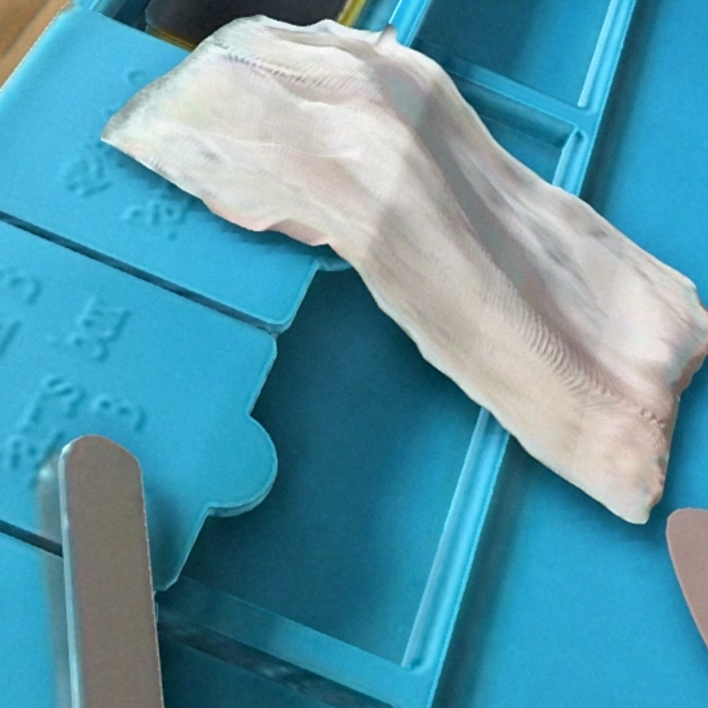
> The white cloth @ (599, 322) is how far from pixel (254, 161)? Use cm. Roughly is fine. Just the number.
6
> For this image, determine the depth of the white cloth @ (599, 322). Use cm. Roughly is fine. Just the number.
20
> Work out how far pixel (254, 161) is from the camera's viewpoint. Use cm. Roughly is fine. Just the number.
19
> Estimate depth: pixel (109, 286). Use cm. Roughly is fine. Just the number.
17
